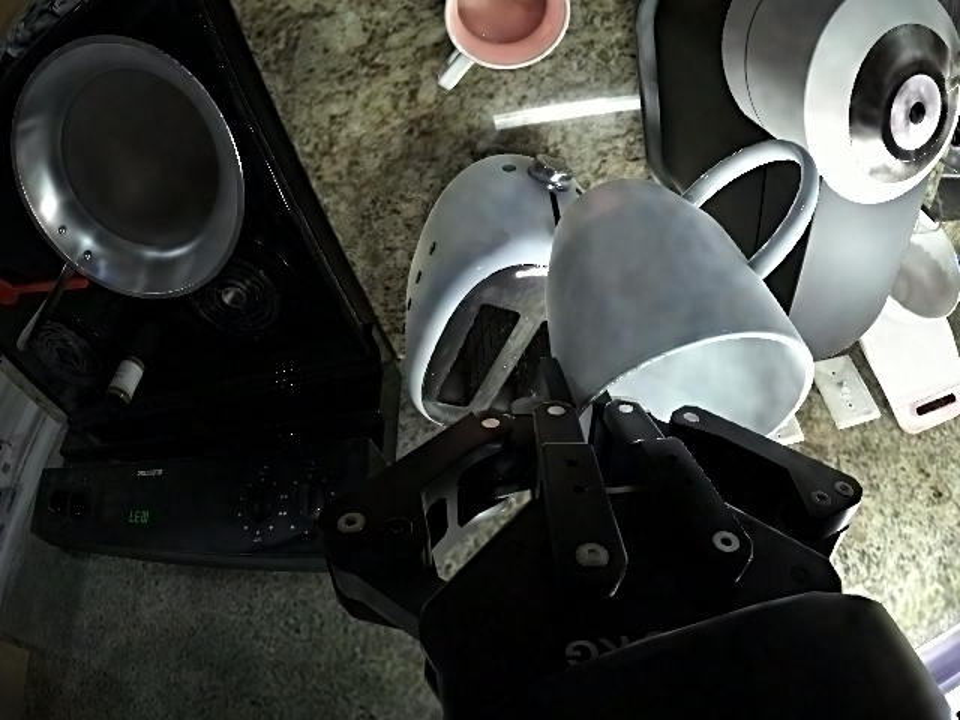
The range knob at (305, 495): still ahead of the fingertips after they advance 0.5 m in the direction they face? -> no
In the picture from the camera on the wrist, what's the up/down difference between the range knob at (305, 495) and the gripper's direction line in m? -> down: 0.267 m
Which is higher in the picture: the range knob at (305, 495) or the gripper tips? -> the gripper tips
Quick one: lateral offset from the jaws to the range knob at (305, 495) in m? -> left: 0.232 m
